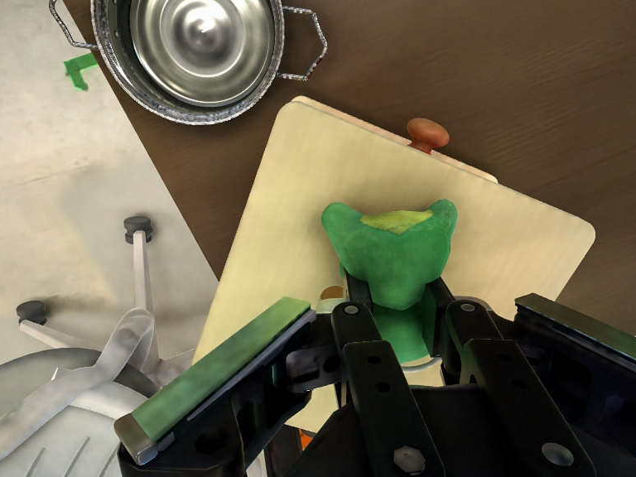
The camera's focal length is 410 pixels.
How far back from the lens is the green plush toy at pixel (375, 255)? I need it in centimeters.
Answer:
14.1 cm from the camera.
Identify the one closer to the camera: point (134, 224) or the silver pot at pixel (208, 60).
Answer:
Should be the silver pot at pixel (208, 60).
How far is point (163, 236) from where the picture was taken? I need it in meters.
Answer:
It's about 1.043 m away.
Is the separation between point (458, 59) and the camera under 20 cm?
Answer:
no
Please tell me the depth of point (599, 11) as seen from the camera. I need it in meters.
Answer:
Depth: 0.245 m.
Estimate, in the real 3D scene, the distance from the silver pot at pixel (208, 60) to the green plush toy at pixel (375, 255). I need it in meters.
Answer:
Estimated: 0.180 m.
